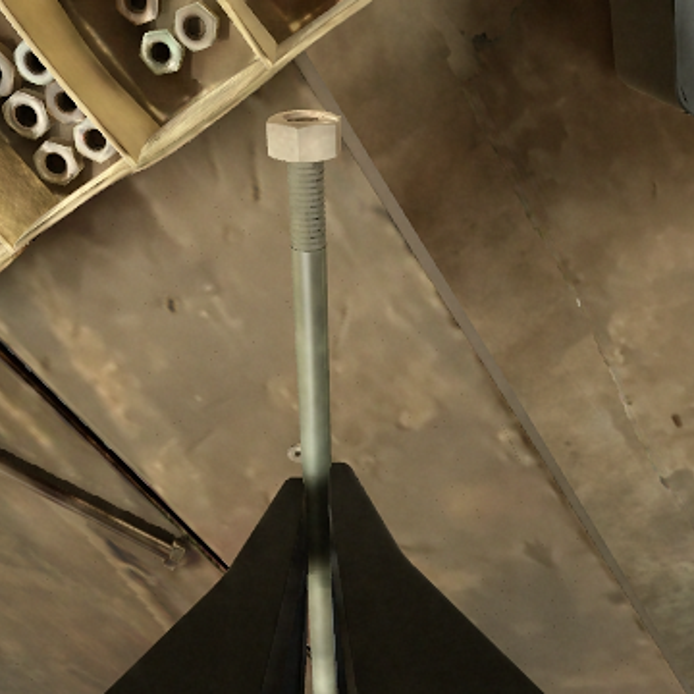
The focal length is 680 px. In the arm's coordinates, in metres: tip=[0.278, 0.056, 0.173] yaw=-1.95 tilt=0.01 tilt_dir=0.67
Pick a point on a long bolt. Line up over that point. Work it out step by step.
Long bolt: at (14, 475)
Where the gripper would land: (325, 225)
Error right in the picture ≈ -0.127 m
Error up in the picture ≈ -0.101 m
Picture right, in the arm's axes = (cos(yaw), sin(yaw)) = (cos(-1.95), sin(-1.95)) = (-0.370, -0.929)
Picture up, in the arm's axes = (-sin(yaw), cos(yaw)) = (0.929, -0.370)
Move = error right × picture right + error up × picture up = -0.127 × (-0.370, -0.929) + (-0.101) × (0.929, -0.370) = (-0.047, 0.155) m
Target = tip + move = (0.278, 0.056) + (-0.047, 0.155) = (0.231, 0.211) m
Distance to move = √((-0.047)² + 0.155²) = 0.162 m
Lined up already (within 0.02 m)? 0.162 ≥ 0.02, so no
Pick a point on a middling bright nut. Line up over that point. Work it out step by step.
Middling bright nut: at (176, 60)
Where the gripper would land: (325, 225)
Error right in the picture ≈ -0.041 m
Error up in the picture ≈ 0.052 m
Picture right, in the arm's axes = (cos(yaw), sin(yaw)) = (cos(-1.95), sin(-1.95)) = (-0.370, -0.929)
Picture up, in the arm's axes = (-sin(yaw), cos(yaw)) = (0.929, -0.370)
Move = error right × picture right + error up × picture up = -0.041 × (-0.370, -0.929) + 0.052 × (0.929, -0.370) = (0.063, 0.019) m
Target = tip + move = (0.278, 0.056) + (0.063, 0.019) = (0.341, 0.075) m
Distance to move = √(0.063² + 0.019²) = 0.066 m
Lined up already (within 0.02 m)? 0.066 ≥ 0.02, so no
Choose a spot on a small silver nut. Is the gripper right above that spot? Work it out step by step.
Small silver nut: at (45, 118)
Where the gripper would land: (325, 225)
Error right in the picture ≈ -0.082 m
Error up in the picture ≈ 0.037 m
Picture right, in the arm's axes = (cos(yaw), sin(yaw)) = (cos(-1.95), sin(-1.95)) = (-0.370, -0.929)
Picture up, in the arm's axes = (-sin(yaw), cos(yaw)) = (0.929, -0.370)
Move = error right × picture right + error up × picture up = -0.082 × (-0.370, -0.929) + 0.037 × (0.929, -0.370) = (0.065, 0.062) m
Target = tip + move = (0.278, 0.056) + (0.065, 0.062) = (0.343, 0.118) m
Distance to move = √(0.065² + 0.062²) = 0.090 m
Lined up (within 0.02 m)? 0.090 ≥ 0.02, so no
